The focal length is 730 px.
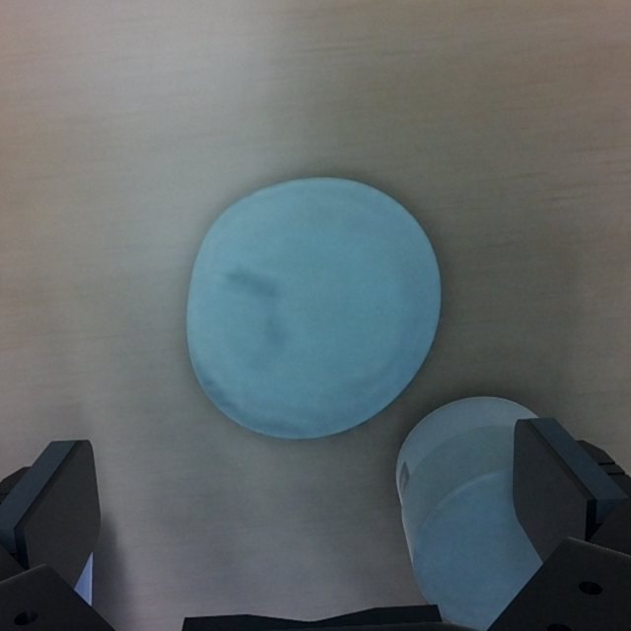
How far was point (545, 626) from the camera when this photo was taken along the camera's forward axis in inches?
2.93

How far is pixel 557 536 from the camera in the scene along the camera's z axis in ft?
0.412

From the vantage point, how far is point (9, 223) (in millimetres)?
204

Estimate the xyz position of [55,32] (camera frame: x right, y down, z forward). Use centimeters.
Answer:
(-6.7, -7.3, 18.8)

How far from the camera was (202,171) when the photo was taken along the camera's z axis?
20.1cm

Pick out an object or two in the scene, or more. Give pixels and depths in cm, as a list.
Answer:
- round disc [343,328]: 21.4 cm

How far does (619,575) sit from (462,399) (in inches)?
5.57

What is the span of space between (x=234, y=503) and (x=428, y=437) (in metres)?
0.069

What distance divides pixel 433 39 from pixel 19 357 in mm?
149

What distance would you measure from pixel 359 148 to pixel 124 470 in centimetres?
12.4

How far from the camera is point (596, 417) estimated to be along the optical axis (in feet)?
0.757

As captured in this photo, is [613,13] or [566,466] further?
[613,13]

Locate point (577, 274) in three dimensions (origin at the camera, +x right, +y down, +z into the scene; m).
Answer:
(0.077, -0.012, 0.214)

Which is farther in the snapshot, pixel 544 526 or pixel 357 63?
pixel 357 63

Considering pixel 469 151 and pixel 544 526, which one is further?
pixel 469 151

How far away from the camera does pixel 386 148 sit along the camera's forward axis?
20.0 centimetres

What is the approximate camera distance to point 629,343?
22.2cm

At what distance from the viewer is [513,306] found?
0.712ft
